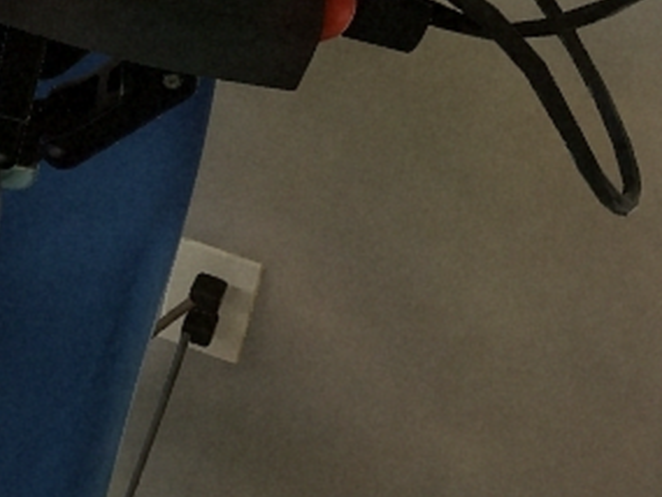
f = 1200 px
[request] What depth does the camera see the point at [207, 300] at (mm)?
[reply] Depth: 929 mm.
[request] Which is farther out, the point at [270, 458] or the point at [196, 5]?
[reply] The point at [270, 458] lies farther out.
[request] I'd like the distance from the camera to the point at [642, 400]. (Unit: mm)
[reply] Depth: 929 mm.
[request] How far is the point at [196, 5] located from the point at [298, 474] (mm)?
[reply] Looks like 888 mm.
